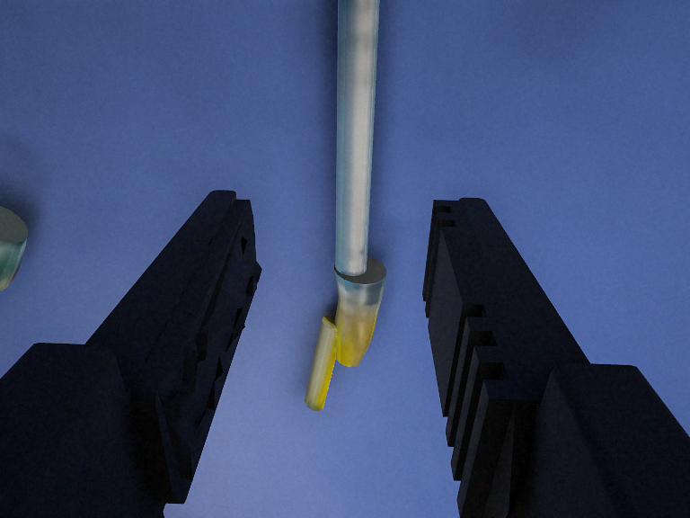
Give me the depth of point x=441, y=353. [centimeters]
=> 5.8 cm
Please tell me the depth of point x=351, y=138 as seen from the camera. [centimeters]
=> 8.5 cm
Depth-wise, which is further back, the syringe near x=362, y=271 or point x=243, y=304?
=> the syringe near x=362, y=271
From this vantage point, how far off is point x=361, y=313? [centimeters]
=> 10.2 cm
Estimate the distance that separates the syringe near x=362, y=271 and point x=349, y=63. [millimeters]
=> 40 mm
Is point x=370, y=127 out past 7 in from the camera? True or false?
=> false
